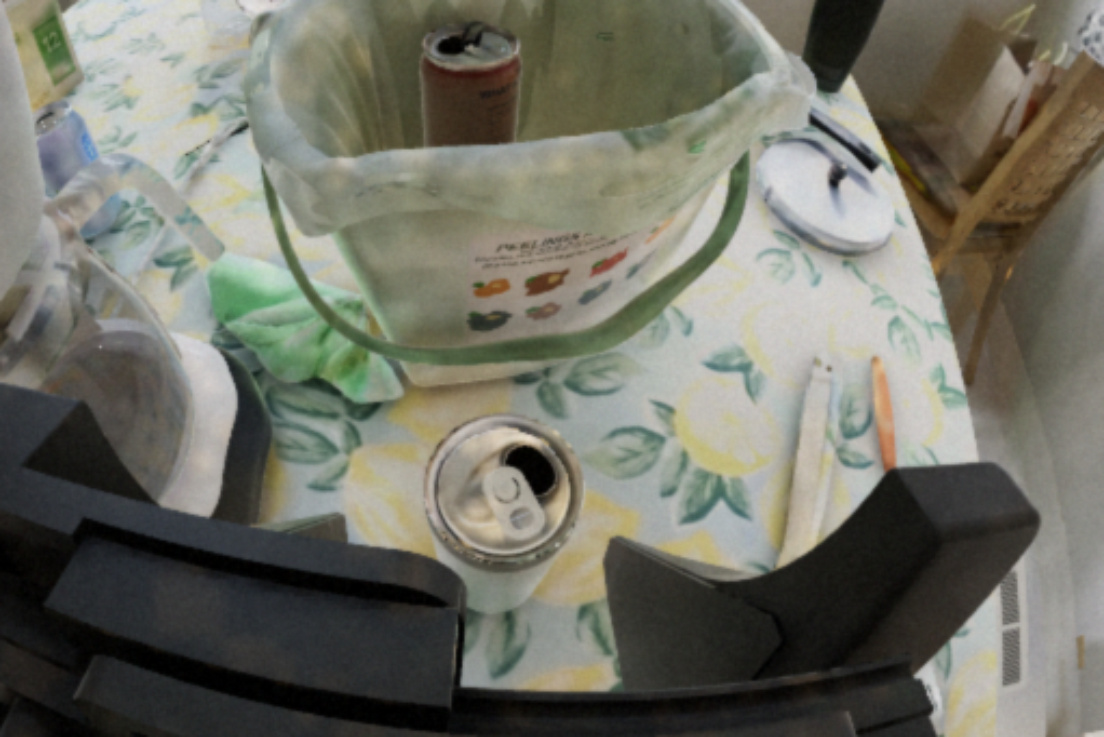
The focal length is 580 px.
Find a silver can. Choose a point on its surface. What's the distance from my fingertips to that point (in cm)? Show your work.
Where the fingertips would meet: pixel (476, 540), depth ≈ 15.1 cm
Silver can: pixel (485, 524), depth ≈ 18.7 cm
Ahead = object depth - fingertip depth = 18.7 - 15.1 = 3.6 cm
Right of the fingertips ≈ 0.2 cm
Down from the fingertips ≈ 0.9 cm
Straight-line distance = √(ahead² + right² + down²) = √(3.6² + 0.2² + 0.9²) = 3.7 cm
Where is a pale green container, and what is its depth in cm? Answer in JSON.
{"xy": [314, 94], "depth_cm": 24.8}
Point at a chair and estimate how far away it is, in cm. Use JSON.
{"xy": [958, 225], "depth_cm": 98.2}
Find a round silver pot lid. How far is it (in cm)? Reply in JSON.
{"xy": [800, 191], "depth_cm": 49.0}
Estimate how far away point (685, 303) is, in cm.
43.7
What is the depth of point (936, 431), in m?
0.371
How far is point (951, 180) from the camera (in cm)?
109.0
